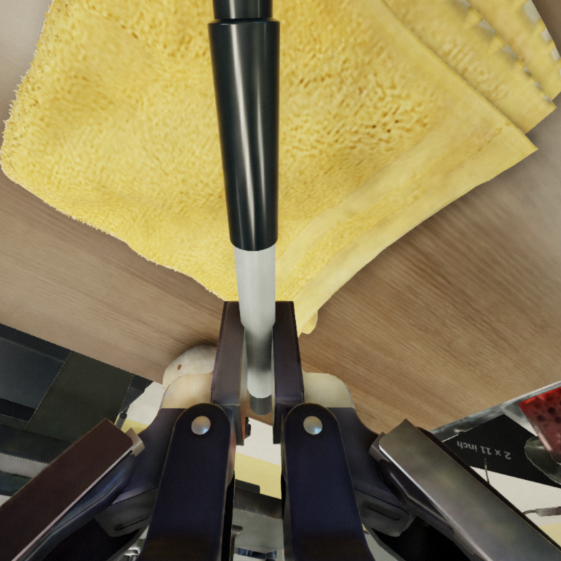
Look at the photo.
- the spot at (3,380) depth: 0.90 m
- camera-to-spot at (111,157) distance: 0.11 m
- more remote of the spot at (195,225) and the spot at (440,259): the spot at (440,259)
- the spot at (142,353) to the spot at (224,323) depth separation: 0.15 m
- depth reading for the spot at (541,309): 0.22 m
